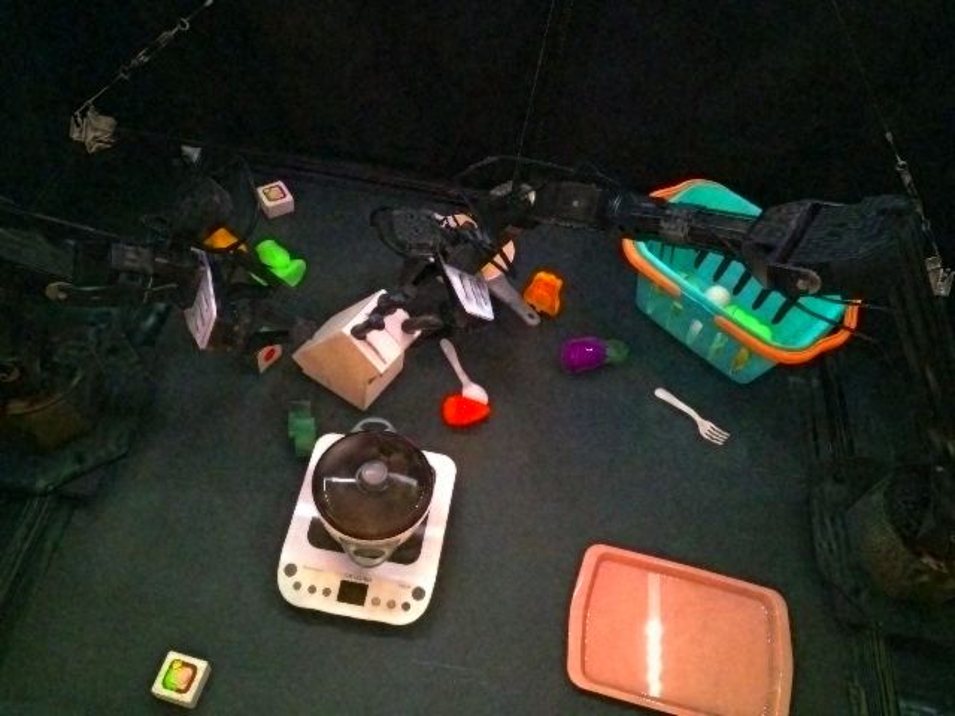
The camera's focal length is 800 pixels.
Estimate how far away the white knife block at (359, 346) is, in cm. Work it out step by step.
True size ≈ 10.3 cm
Edges: (330, 317), (392, 379)
Apparent size = √((392 − 330)² + (379 − 317)²) = 88 px
Distance from the camera = focal length × true size ÷ apparent size = 800 × 10.3 ÷ 88 = 93.6 cm
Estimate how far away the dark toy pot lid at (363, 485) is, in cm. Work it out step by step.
True size ≈ 11.6 cm
Edges: (312, 485), (434, 485)
Apparent size = 434 − 312 = 122 px
Distance from the camera = focal length × true size ÷ apparent size = 800 × 11.6 ÷ 122 = 76.1 cm
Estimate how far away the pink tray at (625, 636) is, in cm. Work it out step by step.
True size ≈ 22.9 cm
Edges: (570, 610), (792, 669)
Apparent size = √((792 − 570)² + (669 − 610)²) = 230 px
Distance from the camera = focal length × true size ÷ apparent size = 800 × 22.9 ÷ 230 = 79.7 cm
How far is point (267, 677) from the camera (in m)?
0.75
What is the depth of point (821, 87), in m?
0.93
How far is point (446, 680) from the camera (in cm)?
76.9
